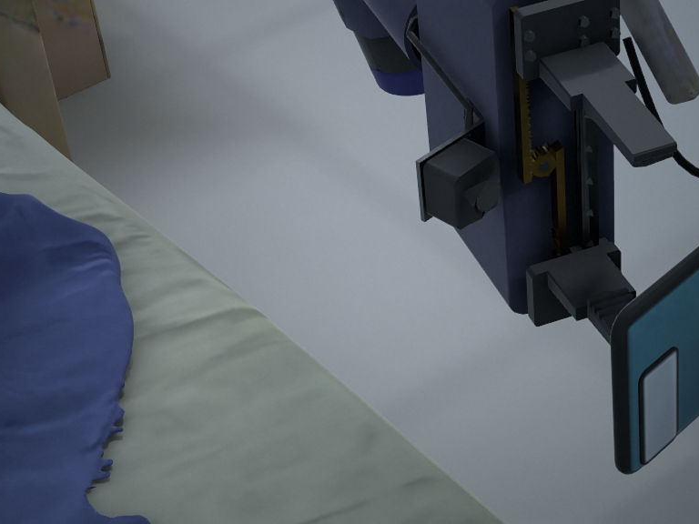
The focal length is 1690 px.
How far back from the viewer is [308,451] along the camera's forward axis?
42.49 inches

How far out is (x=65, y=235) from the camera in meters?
1.25

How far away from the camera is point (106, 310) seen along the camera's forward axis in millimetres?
1185

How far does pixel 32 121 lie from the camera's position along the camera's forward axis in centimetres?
208.4

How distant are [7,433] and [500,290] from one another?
1.733 ft

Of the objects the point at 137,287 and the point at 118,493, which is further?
the point at 137,287

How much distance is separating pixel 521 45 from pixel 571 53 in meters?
0.02

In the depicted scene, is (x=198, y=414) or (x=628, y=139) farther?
(x=198, y=414)

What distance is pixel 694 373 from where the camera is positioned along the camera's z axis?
55.1 cm

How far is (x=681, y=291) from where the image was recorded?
0.52 m

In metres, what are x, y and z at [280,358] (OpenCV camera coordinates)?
(-0.047, 0.066, 1.154)

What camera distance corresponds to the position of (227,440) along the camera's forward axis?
109.6cm

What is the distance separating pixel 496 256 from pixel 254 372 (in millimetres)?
498

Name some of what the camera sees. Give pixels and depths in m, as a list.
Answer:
- slim elongated bar [643,28]: 0.780 m

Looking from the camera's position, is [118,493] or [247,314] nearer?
[118,493]

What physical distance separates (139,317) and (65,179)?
20.0 centimetres

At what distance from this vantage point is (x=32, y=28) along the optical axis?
2.02m

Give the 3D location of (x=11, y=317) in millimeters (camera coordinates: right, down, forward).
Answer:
(-238, 39, 1189)
